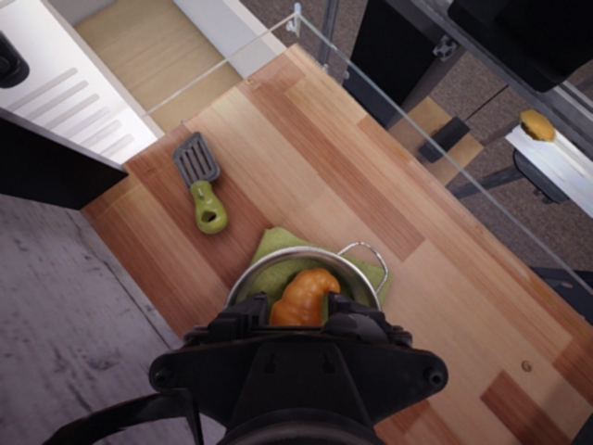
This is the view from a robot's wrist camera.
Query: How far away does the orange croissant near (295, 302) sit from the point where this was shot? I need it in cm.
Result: 12.4
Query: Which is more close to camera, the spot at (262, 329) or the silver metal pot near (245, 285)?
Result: spot at (262, 329)
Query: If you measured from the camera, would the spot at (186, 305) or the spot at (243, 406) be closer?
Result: spot at (243, 406)
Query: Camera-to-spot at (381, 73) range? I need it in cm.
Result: 40.6
